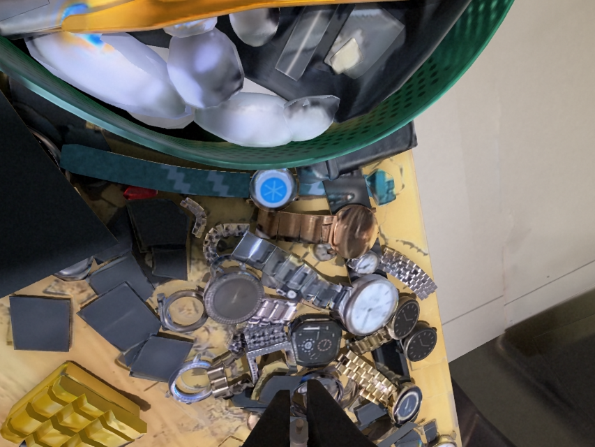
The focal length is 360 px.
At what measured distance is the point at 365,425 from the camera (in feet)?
1.148

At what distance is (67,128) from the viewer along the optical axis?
0.616ft

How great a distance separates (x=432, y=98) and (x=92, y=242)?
19.4 cm

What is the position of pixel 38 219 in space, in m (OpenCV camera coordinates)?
(-0.138, -0.002, 0.189)

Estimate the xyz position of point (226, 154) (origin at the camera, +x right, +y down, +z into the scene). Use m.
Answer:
(-0.034, -0.033, 0.171)

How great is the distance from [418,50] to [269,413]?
149 millimetres

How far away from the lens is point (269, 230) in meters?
0.237

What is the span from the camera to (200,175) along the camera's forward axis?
21.1 centimetres

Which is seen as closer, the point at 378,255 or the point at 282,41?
the point at 282,41

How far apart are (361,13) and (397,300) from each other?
198 mm

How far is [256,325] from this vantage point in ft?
0.869

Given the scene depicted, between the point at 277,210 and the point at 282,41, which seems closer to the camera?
the point at 282,41

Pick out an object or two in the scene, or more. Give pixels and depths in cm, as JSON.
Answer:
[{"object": "dark square sheet", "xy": [149, 358], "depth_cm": 25.4}, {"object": "turquoise watch", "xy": [133, 172], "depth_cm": 19.8}, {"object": "white cotton wool", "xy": [181, 70], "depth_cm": 13.7}, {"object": "rose gold watch", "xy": [360, 235], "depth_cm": 24.3}, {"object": "large white-faced watch", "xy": [377, 295], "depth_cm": 26.6}]

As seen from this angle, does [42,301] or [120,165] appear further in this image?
[42,301]

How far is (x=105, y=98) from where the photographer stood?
137mm

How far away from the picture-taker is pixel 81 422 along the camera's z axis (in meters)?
0.238

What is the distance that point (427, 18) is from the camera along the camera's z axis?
5.88 inches

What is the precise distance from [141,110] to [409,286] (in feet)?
0.736
